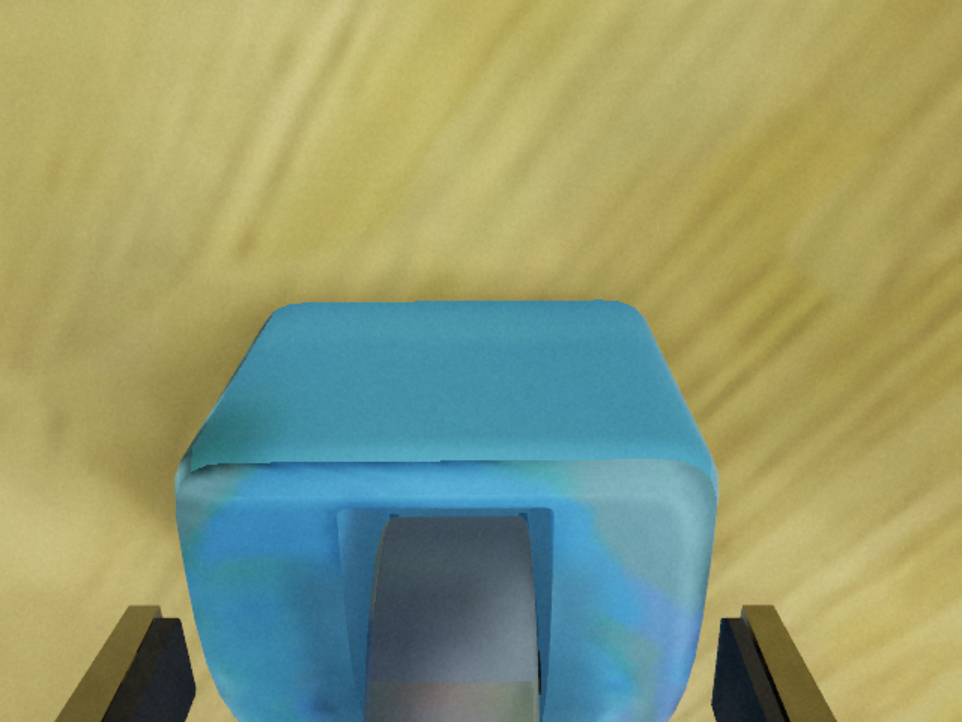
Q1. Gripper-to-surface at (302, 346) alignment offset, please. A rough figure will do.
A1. left 2 cm / up 4 cm

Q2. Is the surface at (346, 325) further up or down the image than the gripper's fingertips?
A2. up

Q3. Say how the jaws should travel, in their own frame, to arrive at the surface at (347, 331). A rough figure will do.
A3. left 1 cm / up 4 cm / forward 1 cm

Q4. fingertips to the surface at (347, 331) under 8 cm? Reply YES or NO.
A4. YES

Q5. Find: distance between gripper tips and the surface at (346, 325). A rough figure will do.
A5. 5 cm

